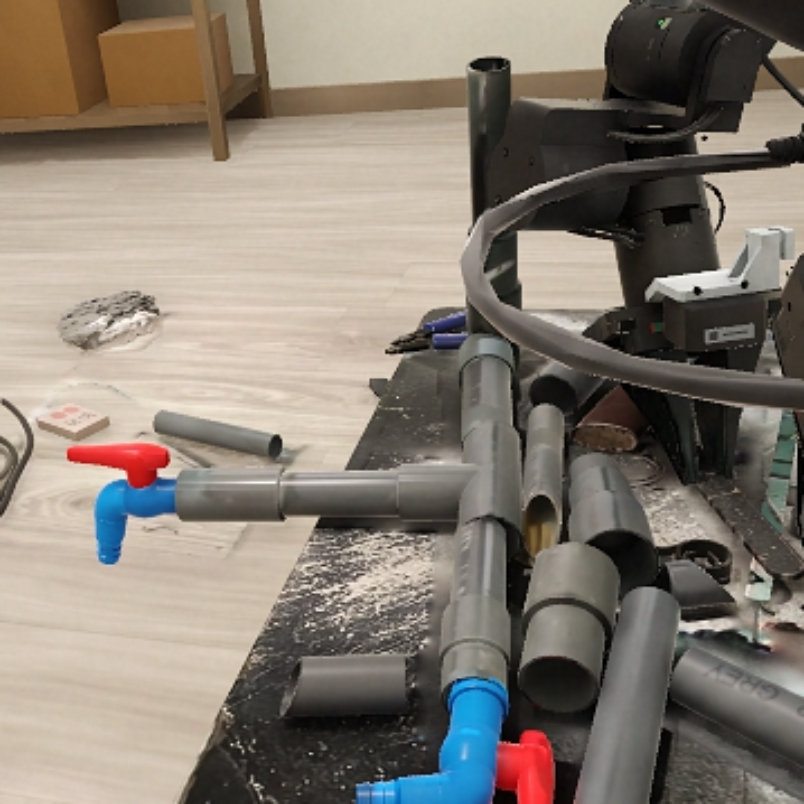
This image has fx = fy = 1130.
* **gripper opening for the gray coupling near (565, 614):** 4.1 centimetres.
